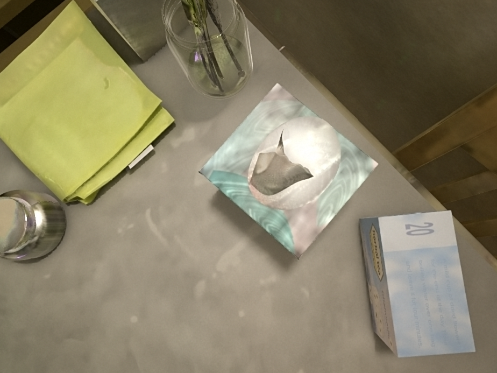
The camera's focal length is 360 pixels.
A gripper closing on the light blue box @ (415, 267) needs an opening of about 98 mm.
To fit around the teal tissue box @ (284, 185), the fingers should spread 112 mm.
The light blue box @ (415, 267) sits 335 mm from the camera.
